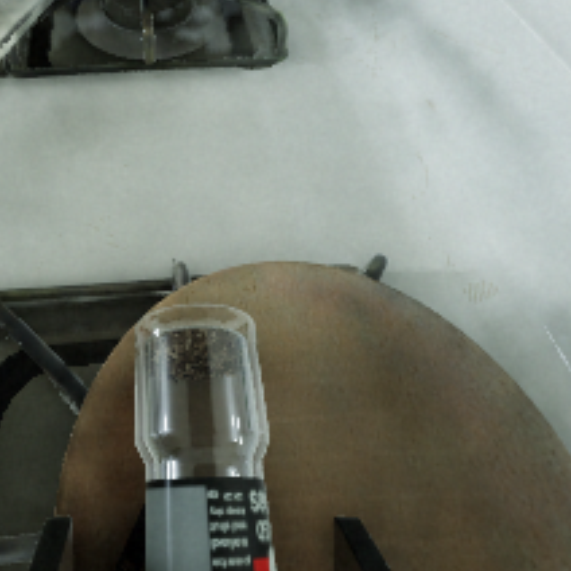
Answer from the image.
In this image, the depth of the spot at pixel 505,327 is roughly 275 mm.
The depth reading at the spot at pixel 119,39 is 337 mm.
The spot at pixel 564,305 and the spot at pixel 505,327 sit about 26 mm from each other.
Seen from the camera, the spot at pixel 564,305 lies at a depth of 262 mm.
